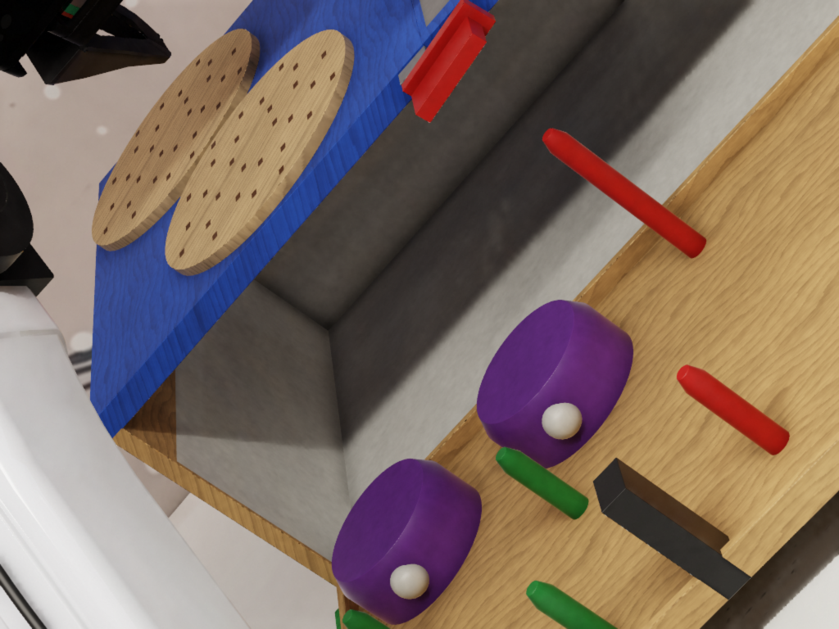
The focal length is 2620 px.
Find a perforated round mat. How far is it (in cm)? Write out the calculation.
Pixel: (292, 90)
Opposite edges: (176, 270), (343, 35)
Span in the image = √((343 - 176)² + (270 - 35)²) = 288 px
Actual span ≈ 12.1 cm
Depth = focal length · actual span / span in the image = 2620 · 12.1 / 288 = 110.1 cm
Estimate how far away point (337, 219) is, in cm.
131.3
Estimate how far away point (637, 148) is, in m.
1.161
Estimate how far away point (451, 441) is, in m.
1.104
